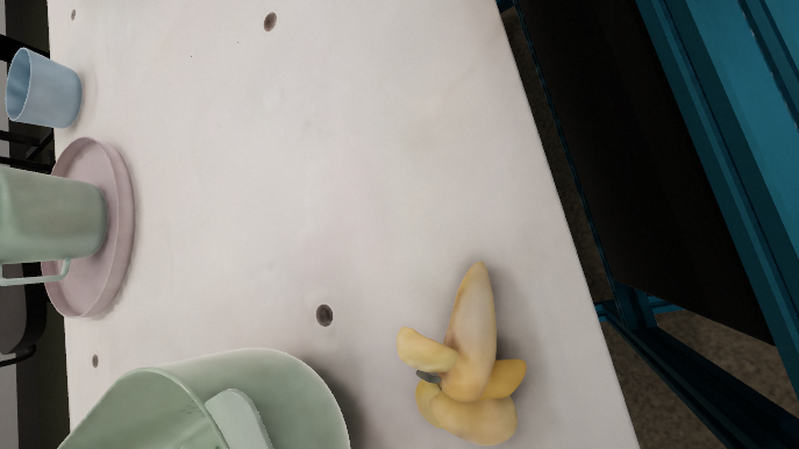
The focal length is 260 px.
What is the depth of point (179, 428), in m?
0.250
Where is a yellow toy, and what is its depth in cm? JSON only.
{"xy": [471, 400], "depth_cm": 14.3}
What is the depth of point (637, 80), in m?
0.211
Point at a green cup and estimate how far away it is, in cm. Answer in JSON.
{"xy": [33, 229], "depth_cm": 31.1}
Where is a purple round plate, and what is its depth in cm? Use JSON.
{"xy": [94, 155], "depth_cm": 39.6}
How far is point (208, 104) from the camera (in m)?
0.297
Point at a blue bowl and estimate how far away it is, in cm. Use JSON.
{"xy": [43, 99], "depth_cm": 39.0}
